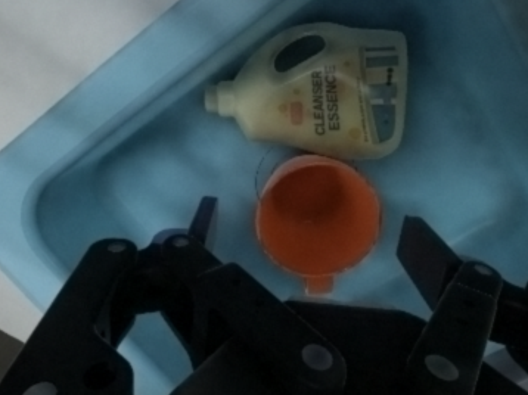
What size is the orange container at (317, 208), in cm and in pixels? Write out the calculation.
Actual span ≈ 5.9 cm
Edges: (271, 176), (361, 259)
Span in pixels = √((361 − 271)² + (259 − 176)²) = 122 px
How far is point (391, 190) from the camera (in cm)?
20.0
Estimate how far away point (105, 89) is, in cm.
13.1
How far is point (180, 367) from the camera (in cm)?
18.0
